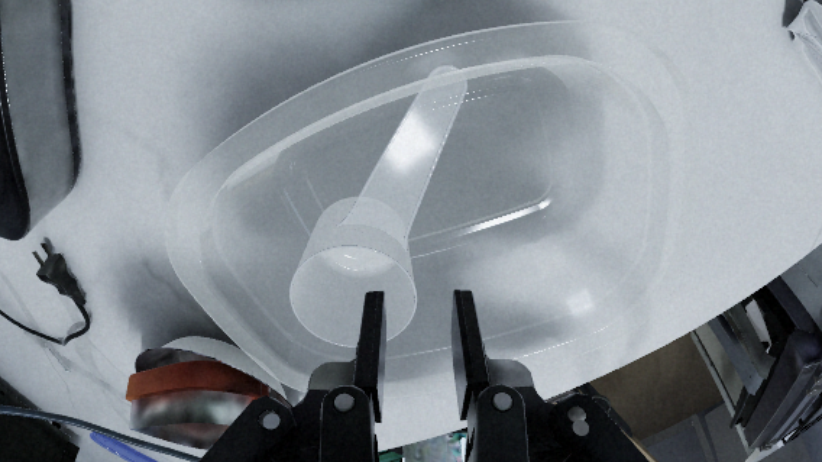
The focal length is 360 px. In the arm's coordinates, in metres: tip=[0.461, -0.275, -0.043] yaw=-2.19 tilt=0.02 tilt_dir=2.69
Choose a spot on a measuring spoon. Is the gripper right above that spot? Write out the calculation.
Measuring spoon: pixel (356, 232)
Where the gripper would land: (417, 227)
Offset right in the image ≈ -0.021 m
Offset up in the image ≈ 0.022 m
Image right, in the arm's axes = (cos(yaw), sin(yaw)) = (cos(-2.19), sin(-2.19)) = (-0.580, -0.814)
Image up, in the arm's axes = (-sin(yaw), cos(yaw)) = (0.814, -0.580)
Move = offset right × image right + offset up × image up = -0.021 × (-0.580, -0.814) + 0.022 × (0.814, -0.580) = (0.030, 0.004) m
New position = tip + move = (0.461, -0.275) + (0.030, 0.004) = (0.491, -0.271) m
Length of the move = √(0.030² + 0.004²) = 0.030 m
Lined up (within 0.02 m)? 0.030 ≥ 0.02, so no
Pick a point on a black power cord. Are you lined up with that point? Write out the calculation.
Black power cord: pixel (57, 267)
Where the gripper would land: (417, 227)
Offset right in the image ≈ -0.248 m
Offset up in the image ≈ -0.012 m
Image right, in the arm's axes = (cos(yaw), sin(yaw)) = (cos(-2.19), sin(-2.19)) = (-0.580, -0.814)
Image up, in the arm's axes = (-sin(yaw), cos(yaw)) = (0.814, -0.580)
Move = offset right × image right + offset up × image up = -0.248 × (-0.580, -0.814) + (-0.012) × (0.814, -0.580) = (0.134, 0.209) m
New position = tip + move = (0.461, -0.275) + (0.134, 0.209) = (0.595, -0.066) m
Length of the move = √(0.134² + 0.209²) = 0.248 m
Lined up (within 0.02 m)? 0.248 ≥ 0.02, so no
